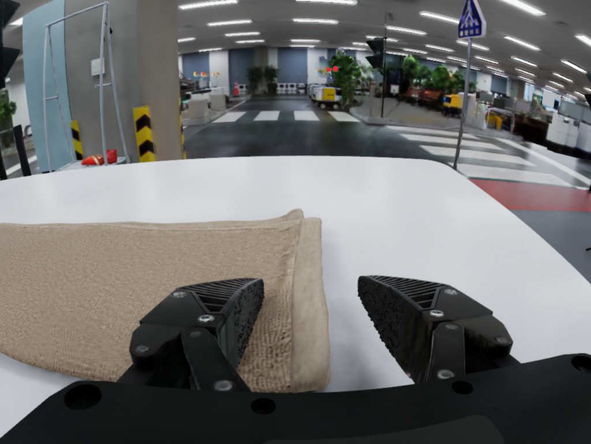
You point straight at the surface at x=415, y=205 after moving 12 cm to the right and 4 cm up.
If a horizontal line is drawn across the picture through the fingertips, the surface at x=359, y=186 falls above it.
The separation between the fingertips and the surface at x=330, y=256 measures 6 cm.
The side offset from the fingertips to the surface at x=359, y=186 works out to 7 cm to the right.
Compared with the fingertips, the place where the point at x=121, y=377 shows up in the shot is lower.
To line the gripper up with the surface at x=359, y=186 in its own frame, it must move 6 cm up.
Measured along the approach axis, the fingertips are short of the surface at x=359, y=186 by 19 cm.
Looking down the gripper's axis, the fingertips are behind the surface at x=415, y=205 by 14 cm.
